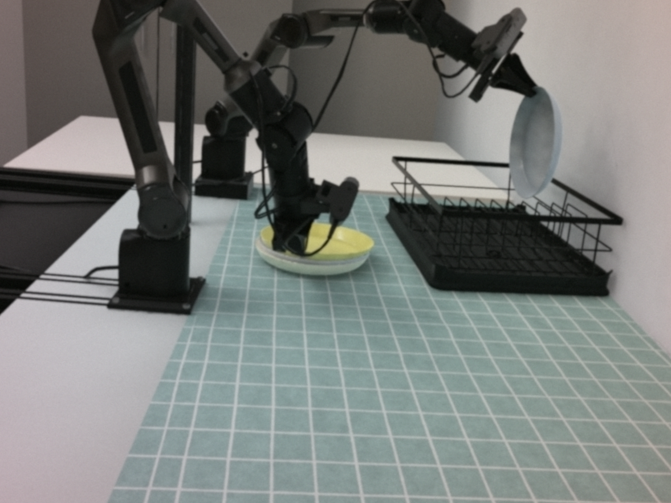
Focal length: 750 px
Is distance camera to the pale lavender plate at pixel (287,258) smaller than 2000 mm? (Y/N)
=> Y.
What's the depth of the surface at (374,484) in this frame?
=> Approximately 683 mm.
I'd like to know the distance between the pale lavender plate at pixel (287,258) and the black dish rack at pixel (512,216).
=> I get 354 mm.
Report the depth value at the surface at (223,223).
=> I'd estimate 1410 mm.
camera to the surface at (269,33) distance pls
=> Approximately 1425 mm.
